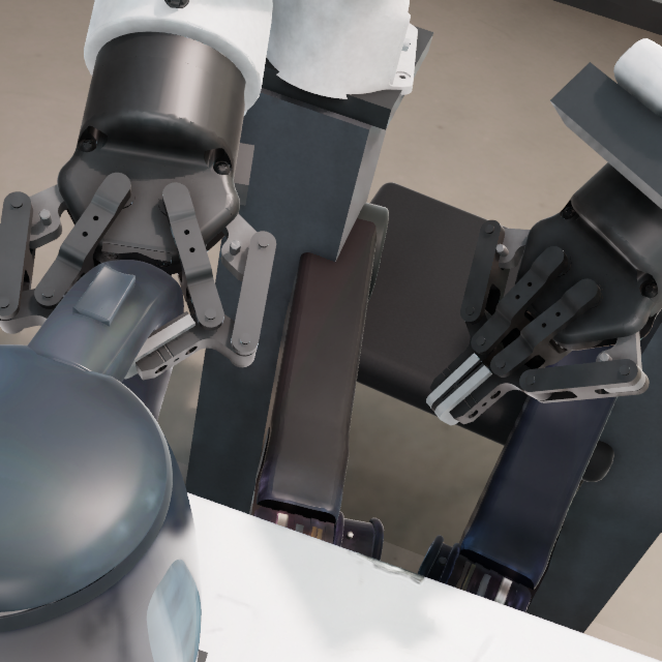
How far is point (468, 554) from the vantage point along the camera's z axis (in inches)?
34.41

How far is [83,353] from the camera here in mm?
357

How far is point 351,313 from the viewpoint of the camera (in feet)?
3.431

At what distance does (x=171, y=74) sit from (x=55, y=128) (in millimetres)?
1852

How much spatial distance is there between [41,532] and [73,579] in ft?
0.060

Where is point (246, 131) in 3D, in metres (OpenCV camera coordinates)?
(-0.091, -0.216, 1.018)

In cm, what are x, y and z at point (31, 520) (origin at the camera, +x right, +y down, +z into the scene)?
(-9.6, 6.1, 30.1)

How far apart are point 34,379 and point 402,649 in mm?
315

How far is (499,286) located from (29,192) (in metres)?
1.646

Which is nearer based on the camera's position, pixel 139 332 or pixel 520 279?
pixel 139 332

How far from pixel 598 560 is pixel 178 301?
101.3cm

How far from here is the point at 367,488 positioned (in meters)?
1.593

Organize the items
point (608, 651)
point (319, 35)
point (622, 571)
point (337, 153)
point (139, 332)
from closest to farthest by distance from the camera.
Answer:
point (139, 332)
point (608, 651)
point (319, 35)
point (337, 153)
point (622, 571)

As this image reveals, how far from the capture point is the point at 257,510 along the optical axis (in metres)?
0.873

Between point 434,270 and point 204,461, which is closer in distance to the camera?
point 434,270

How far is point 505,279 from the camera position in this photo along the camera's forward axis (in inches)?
20.79

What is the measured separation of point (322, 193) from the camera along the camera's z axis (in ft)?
3.410

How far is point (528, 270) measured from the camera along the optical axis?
500 mm

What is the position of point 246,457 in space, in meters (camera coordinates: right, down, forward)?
(-0.123, 0.185, 1.373)

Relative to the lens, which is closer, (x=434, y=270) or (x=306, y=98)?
(x=306, y=98)

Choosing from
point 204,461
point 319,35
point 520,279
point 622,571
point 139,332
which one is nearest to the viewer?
point 139,332

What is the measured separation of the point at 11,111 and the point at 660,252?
1.994 metres

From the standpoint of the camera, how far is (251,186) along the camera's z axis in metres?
1.062
